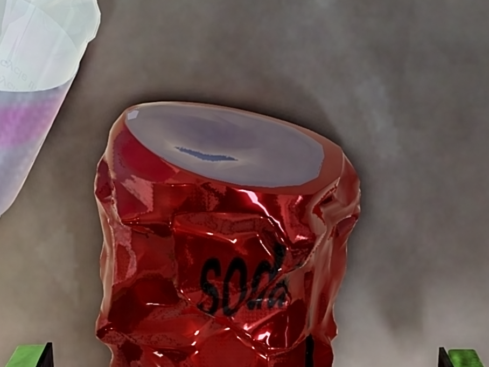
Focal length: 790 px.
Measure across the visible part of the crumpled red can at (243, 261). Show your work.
Real span ~ 5.4 cm
Endpoints: (99, 261), (346, 261)
Apparent span = 346 - 99 = 247 px
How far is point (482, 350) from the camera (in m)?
0.207
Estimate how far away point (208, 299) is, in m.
0.150
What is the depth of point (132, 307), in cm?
15.8
